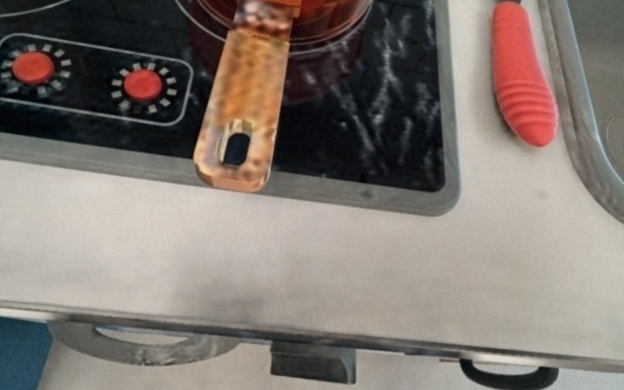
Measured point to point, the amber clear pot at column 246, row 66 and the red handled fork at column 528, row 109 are 0.11m apart.
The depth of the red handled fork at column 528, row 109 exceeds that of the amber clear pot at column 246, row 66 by 0.03m.
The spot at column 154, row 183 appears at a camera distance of 0.13m.
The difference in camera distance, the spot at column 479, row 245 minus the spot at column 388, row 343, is 0.05m.
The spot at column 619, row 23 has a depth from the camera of 0.25m.
